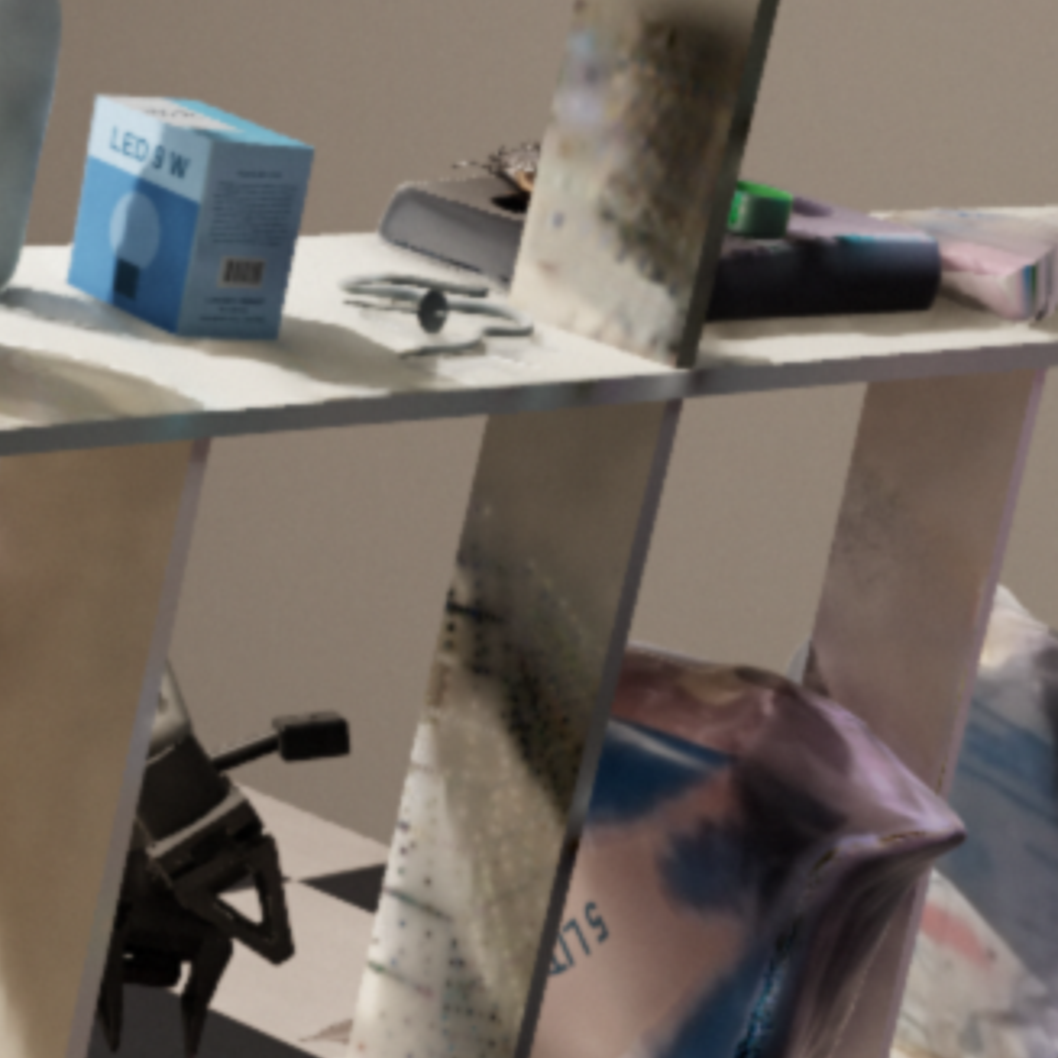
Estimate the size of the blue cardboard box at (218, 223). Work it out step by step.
True size ≈ 12.4 cm
Edge pixels: (81, 200), (296, 236)
Size in the image = √((296 - 81)² + (236 - 200)²) = 218 px
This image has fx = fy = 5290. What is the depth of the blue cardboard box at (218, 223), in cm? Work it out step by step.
Distance from the camera = focal length × true size / size in the image = 5290 × 12.4 / 218 = 300.9 cm
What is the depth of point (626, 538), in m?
3.020
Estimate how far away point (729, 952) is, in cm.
333.3
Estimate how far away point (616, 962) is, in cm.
337.7
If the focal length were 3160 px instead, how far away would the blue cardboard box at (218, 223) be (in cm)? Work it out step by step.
Distance from the camera = focal length × true size / size in the image = 3160 × 12.4 / 218 = 179.7 cm
